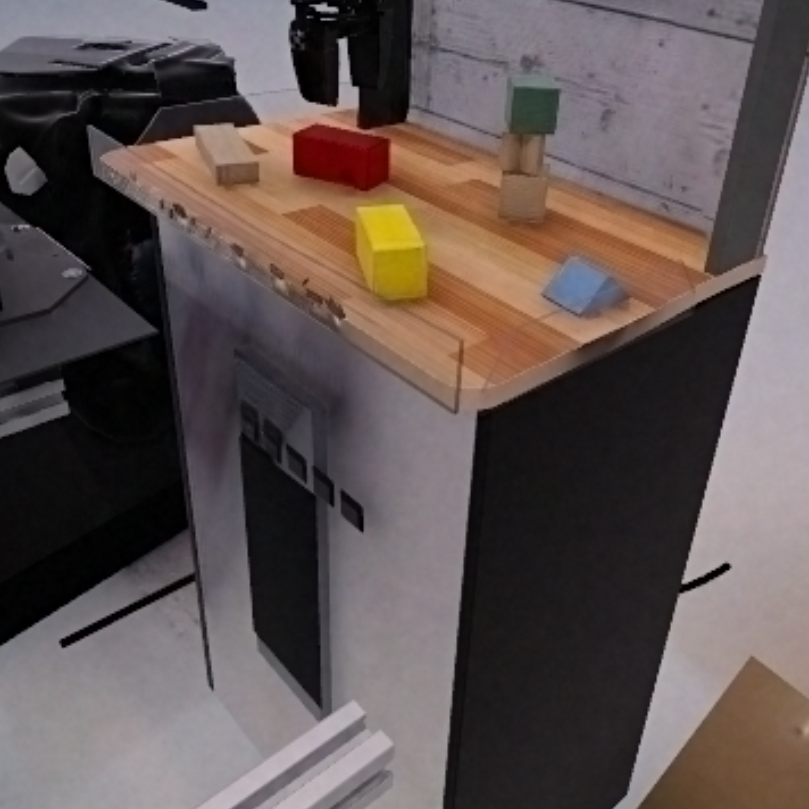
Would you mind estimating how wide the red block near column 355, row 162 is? 4 cm
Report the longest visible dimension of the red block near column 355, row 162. 7 cm
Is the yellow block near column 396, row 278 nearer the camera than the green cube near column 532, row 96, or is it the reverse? the yellow block
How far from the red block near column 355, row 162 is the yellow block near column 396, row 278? 16 cm
